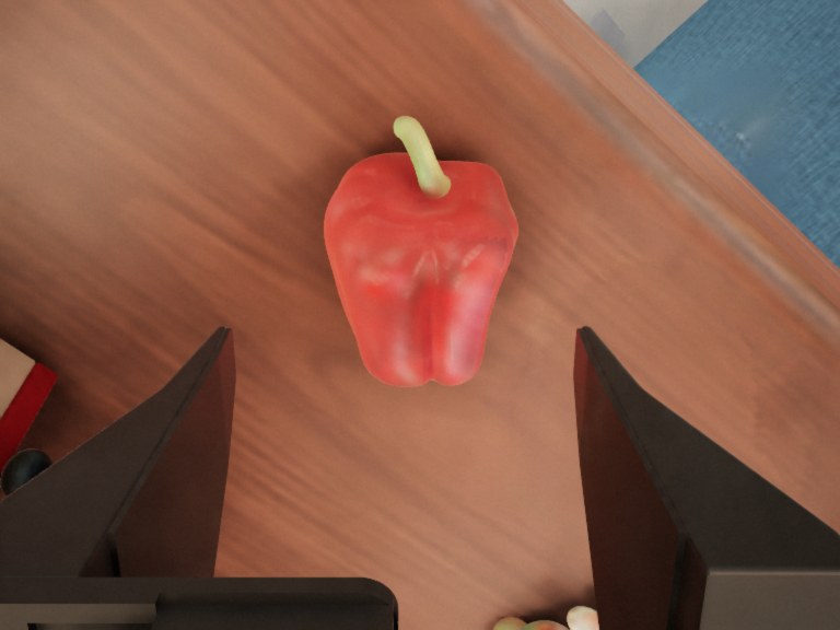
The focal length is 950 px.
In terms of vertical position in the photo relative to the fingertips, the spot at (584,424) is further down.
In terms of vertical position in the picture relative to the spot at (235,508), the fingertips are further up.
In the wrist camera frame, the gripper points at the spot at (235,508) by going down.
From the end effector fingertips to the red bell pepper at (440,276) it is 45 millimeters.
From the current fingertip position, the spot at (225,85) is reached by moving 50 millimeters to the left, 40 millimeters up and 86 millimeters forward.
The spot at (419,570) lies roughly 177 millimeters from the fingertips.
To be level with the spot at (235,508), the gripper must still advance 103 millimeters.
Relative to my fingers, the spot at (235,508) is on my left.
